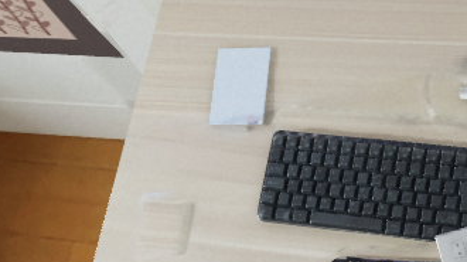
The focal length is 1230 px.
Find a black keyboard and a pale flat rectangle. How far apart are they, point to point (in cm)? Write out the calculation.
Black keyboard: at (389, 174), depth ≈ 158.6 cm
Pale flat rectangle: at (232, 70), depth ≈ 173.5 cm
Offset across the image ≈ 24.7 cm
Depth offset = 173.5 - 158.6 = 14.9 cm
Straight-line distance = √(offset across the image² + depth offset²) = √(24.7² + 14.9²) = 28.8 cm
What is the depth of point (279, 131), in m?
1.654
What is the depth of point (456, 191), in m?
1.556
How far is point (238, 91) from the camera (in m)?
1.715
